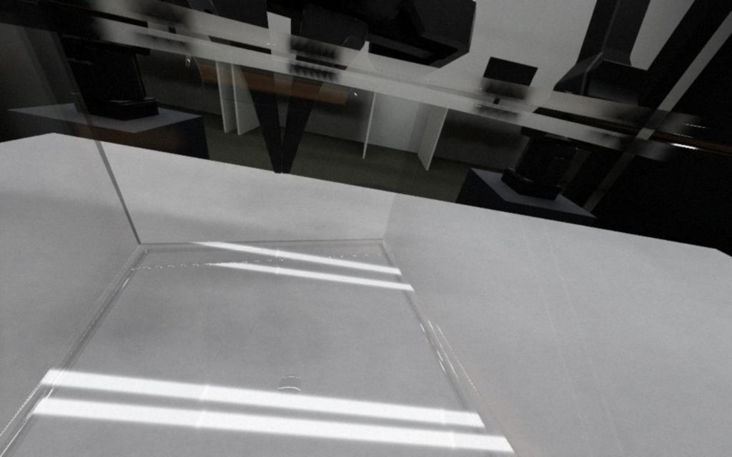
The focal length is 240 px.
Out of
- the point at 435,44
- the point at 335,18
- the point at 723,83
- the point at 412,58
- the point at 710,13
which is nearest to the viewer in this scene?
the point at 335,18

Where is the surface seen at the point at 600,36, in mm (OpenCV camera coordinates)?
(279, -229, 287)

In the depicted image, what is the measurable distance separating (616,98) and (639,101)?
1.251m

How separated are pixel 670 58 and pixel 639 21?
1218 millimetres

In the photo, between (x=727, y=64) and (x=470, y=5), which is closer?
(x=470, y=5)

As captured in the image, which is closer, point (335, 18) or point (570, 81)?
point (335, 18)

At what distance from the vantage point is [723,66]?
3.368ft

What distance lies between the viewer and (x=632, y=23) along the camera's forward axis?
0.278m

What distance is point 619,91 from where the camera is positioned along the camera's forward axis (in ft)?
0.921

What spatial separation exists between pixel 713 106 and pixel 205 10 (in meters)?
1.856

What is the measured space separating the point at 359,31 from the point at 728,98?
1.787 m

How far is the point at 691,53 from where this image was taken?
94.5cm

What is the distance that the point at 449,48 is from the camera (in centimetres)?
13.5

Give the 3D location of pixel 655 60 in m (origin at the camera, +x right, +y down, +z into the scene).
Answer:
(1.221, -0.709, 1.015)

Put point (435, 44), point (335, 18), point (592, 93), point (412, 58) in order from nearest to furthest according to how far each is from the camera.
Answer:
point (335, 18) < point (435, 44) < point (412, 58) < point (592, 93)

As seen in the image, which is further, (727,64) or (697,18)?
(727,64)

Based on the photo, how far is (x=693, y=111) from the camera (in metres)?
1.100

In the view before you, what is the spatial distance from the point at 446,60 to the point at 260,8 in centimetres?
10.1

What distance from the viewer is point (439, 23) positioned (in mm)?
115

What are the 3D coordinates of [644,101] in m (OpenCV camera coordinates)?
(1.197, -0.545, 1.036)

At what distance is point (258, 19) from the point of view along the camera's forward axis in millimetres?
98

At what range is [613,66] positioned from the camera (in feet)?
0.892
